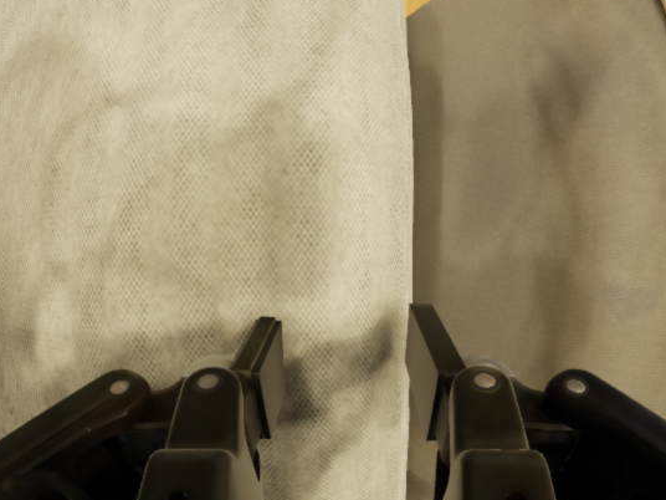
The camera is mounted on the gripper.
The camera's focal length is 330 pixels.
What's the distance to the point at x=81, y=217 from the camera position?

7.8 centimeters

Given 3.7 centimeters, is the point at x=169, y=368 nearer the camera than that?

no

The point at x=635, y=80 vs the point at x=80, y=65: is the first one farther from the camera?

yes

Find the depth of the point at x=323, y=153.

8.7 centimeters

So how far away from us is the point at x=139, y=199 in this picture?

7.9 centimeters

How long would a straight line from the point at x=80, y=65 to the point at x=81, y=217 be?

5.4 centimeters

